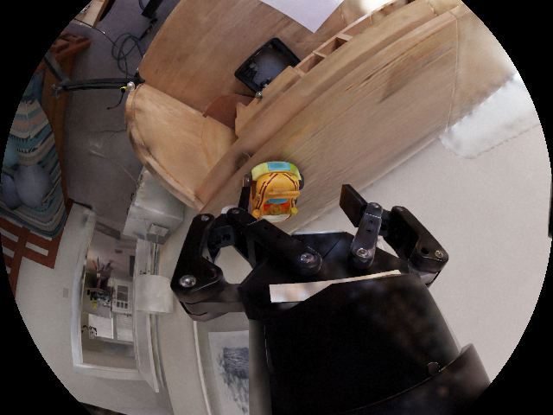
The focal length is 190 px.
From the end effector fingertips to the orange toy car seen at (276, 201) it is 0.108m.
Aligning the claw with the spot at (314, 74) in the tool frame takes 0.048m right and 0.125m up.
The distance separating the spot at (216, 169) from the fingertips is 0.236m.
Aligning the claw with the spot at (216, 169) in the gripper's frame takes 0.121m left and 0.044m down.
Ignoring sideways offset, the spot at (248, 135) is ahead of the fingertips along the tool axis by 0.174m.
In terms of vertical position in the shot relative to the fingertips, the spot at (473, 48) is further up.
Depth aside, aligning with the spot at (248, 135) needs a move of 0.053m left and 0.024m up.
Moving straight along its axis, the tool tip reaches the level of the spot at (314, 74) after 0.139m.
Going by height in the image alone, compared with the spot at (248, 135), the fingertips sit lower.
